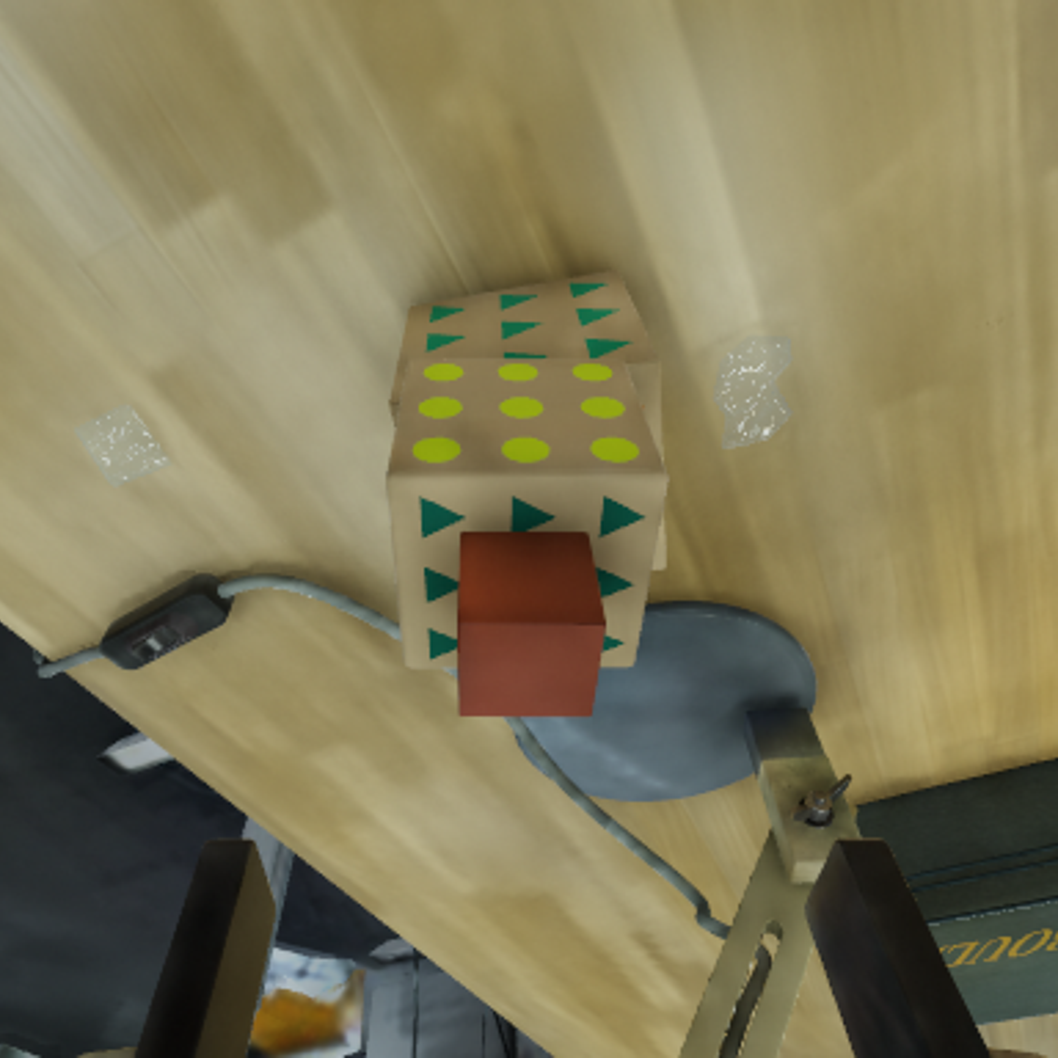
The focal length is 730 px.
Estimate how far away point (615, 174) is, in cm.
21.7
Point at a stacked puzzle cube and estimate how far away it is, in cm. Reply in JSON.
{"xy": [574, 414], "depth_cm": 15.4}
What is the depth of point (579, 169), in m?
0.22
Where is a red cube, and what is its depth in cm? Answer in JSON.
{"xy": [552, 626], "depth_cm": 12.2}
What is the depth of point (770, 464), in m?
0.28
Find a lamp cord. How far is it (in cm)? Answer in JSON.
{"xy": [516, 725], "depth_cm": 33.2}
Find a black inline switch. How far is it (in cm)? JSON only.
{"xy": [169, 610], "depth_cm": 30.1}
